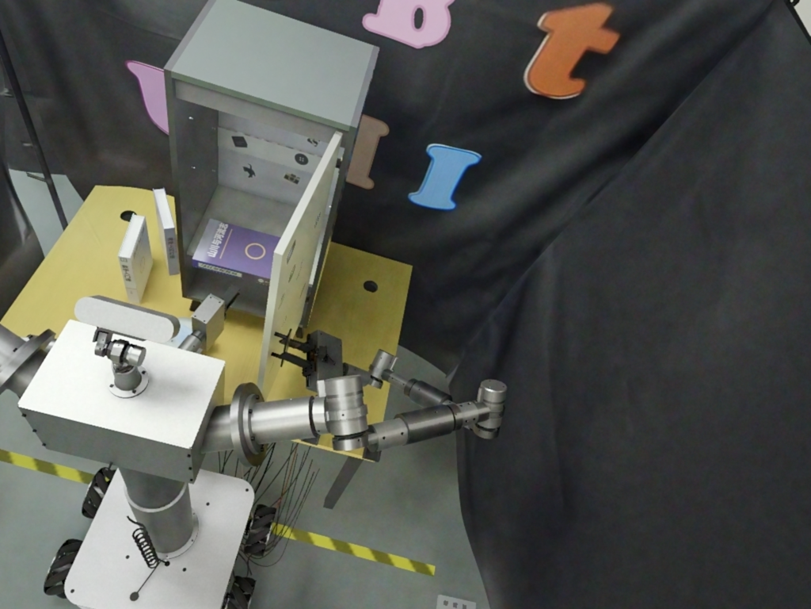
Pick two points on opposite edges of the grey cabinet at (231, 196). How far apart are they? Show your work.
True size ≈ 40.7 cm
Edge pixels: (172, 181), (334, 222)
Size in the image = √((334 - 172)² + (222 - 181)²) = 167 px
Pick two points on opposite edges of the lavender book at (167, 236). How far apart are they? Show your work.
True size ≈ 29.4 cm
Edge pixels: (161, 189), (173, 274)
Size in the image = √((173 - 161)² + (274 - 189)²) = 86 px
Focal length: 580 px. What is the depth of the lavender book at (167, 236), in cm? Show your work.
Distance = focal length × true size / size in the image = 580 × 29.4 / 86 = 198.3 cm
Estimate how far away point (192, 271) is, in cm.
179.6
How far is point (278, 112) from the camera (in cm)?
123.3
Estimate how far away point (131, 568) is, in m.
1.881
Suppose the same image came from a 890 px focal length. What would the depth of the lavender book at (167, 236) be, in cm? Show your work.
Distance = focal length × true size / size in the image = 890 × 29.4 / 86 = 304.3 cm
